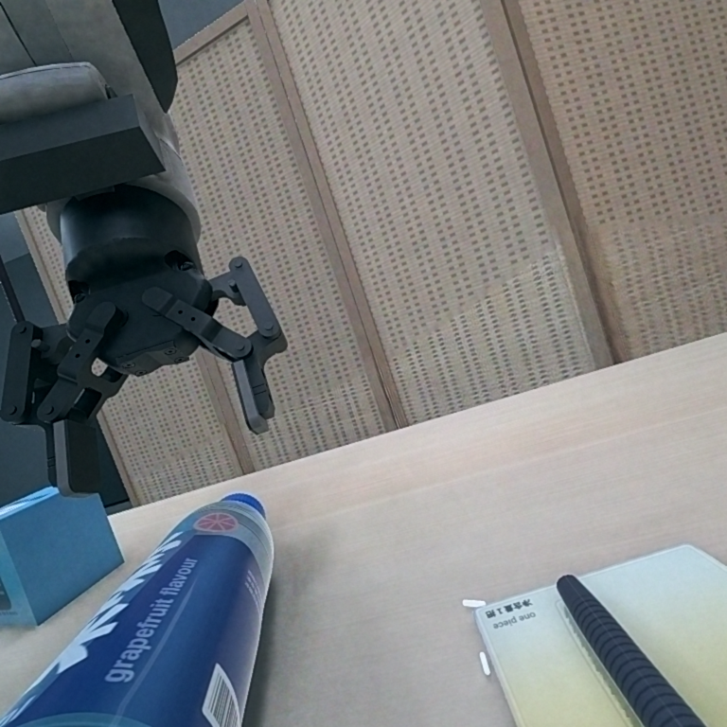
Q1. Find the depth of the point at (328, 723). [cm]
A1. 13.2

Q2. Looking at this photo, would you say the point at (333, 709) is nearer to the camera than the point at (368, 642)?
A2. yes

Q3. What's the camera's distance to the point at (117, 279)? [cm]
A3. 22.0

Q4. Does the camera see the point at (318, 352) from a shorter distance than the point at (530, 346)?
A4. no

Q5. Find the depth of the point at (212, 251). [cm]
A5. 106.9

